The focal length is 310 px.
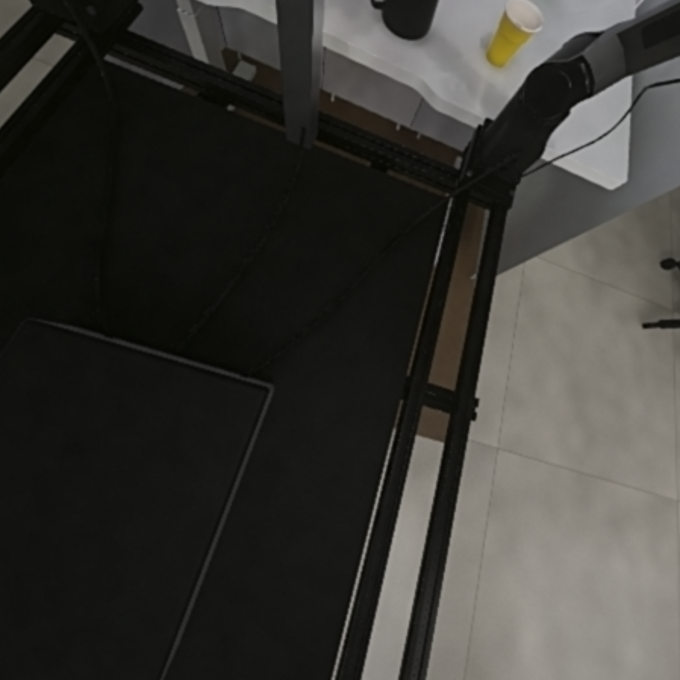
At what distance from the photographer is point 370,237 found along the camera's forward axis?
0.413m

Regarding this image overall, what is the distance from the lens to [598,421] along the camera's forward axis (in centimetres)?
118.0

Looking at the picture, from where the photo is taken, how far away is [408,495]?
1096 millimetres

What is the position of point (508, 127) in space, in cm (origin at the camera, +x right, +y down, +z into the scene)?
(21.9, -27.7, 32.9)

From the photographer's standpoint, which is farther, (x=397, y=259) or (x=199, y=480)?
(x=397, y=259)

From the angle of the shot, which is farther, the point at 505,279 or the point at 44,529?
the point at 505,279

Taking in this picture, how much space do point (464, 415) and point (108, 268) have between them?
0.455 metres

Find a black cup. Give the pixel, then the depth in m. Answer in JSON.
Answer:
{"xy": [403, 2], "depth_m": 0.393}

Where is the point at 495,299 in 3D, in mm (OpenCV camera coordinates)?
(649, -187, 1177)

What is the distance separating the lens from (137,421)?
0.314 metres

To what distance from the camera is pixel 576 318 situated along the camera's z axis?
3.957 ft

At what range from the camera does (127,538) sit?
1.013 feet

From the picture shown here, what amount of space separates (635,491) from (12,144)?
6.181ft

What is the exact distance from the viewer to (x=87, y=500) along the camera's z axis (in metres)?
0.308

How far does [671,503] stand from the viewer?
1.184 m

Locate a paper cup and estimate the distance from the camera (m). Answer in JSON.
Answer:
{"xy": [503, 47], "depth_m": 0.426}

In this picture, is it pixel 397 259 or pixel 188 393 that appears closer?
pixel 188 393

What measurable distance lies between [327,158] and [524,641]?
1500 millimetres

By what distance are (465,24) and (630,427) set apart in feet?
4.993
